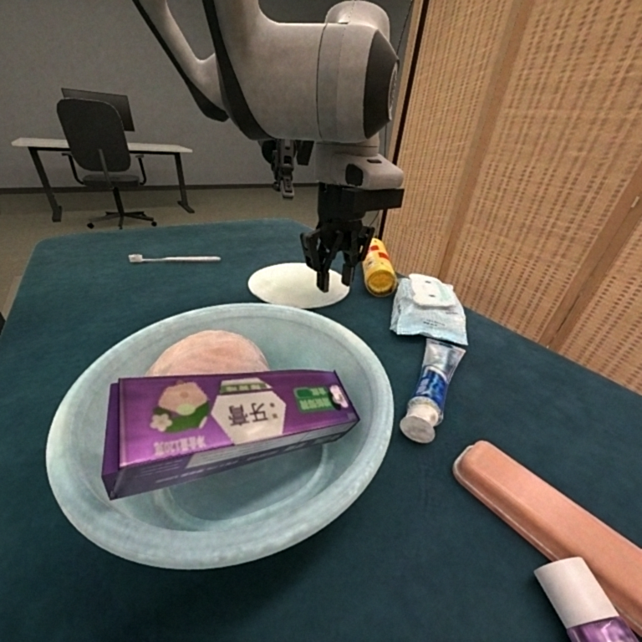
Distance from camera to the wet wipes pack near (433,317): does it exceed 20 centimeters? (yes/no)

Yes.

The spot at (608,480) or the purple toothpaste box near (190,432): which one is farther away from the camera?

spot at (608,480)

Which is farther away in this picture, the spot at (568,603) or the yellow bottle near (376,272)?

yellow bottle near (376,272)

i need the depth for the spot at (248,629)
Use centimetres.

18.7

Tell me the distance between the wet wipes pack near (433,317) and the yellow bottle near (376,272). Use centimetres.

14.8

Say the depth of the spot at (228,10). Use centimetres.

23.7

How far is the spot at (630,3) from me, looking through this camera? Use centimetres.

68.2

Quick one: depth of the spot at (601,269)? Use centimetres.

80.4

